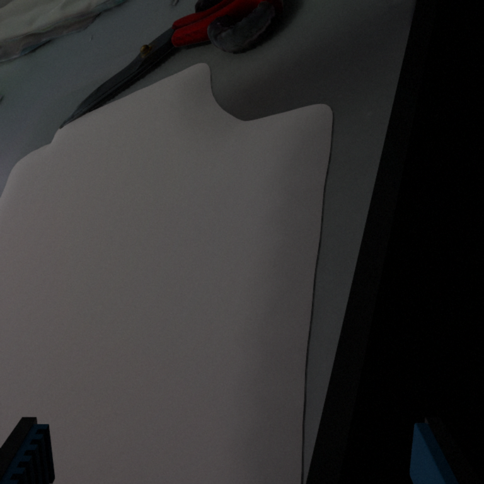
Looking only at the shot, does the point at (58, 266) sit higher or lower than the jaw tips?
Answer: higher
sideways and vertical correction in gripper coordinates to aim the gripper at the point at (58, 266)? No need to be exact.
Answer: left by 15 cm / down by 7 cm
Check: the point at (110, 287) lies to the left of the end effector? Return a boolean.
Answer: true
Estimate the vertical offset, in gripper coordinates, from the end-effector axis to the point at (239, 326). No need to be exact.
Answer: down by 5 cm
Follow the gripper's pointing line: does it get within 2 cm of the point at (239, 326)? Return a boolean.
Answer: false
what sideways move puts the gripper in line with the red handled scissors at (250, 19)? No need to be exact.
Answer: right by 1 cm
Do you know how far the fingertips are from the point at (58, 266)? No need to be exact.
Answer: about 36 cm
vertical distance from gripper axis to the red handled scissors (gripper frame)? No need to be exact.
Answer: up by 13 cm
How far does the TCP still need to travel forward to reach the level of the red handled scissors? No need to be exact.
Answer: about 39 cm
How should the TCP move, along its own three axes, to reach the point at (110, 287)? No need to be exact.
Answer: left by 9 cm / down by 6 cm / forward by 27 cm
